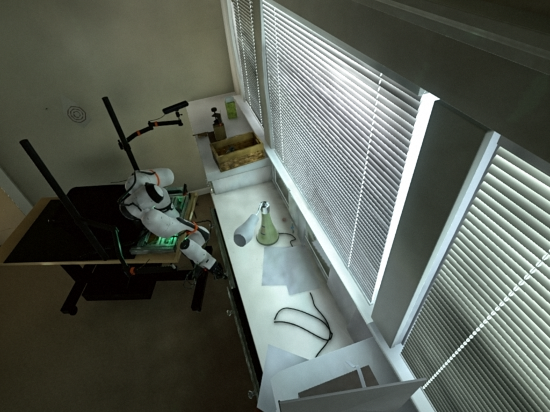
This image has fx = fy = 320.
distance from camera to the wooden crate at [254, 151]: 2.0 metres
the green desk lamp at [246, 229] distance from viewpoint: 1.5 metres
depth at the spot at [158, 28]: 2.4 metres
